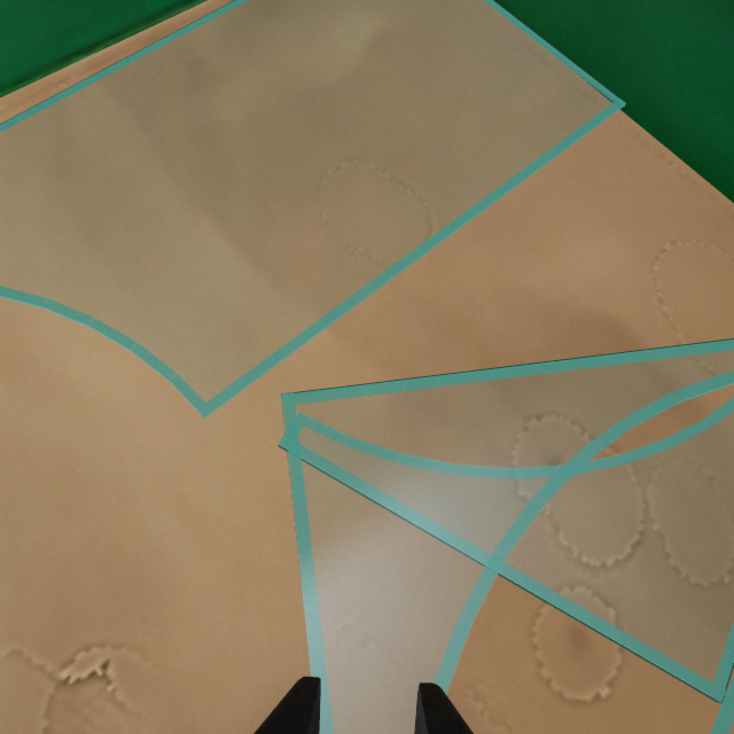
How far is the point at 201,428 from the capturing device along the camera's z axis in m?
0.145

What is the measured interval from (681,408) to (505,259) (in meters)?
0.054

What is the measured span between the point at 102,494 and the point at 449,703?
84 millimetres

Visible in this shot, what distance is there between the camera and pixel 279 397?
0.486 ft

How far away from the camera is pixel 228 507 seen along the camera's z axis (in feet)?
0.453

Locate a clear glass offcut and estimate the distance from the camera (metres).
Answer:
[237, 262], 0.159 metres

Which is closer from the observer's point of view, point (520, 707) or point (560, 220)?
point (520, 707)

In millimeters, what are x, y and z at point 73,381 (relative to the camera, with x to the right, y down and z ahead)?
(-65, 3, 148)

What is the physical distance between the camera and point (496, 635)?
130 mm

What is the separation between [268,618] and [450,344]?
0.072 meters

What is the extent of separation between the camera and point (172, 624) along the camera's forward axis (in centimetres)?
12.9

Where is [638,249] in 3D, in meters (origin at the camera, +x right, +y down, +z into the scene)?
(0.069, -0.030, 0.169)

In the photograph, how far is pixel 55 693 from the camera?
0.123 metres

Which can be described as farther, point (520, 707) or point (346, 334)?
point (346, 334)

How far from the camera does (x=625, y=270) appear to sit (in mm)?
166

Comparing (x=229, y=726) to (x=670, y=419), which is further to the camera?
(x=670, y=419)

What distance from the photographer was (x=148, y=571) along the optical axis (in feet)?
0.434

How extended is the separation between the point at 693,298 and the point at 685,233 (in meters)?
0.019
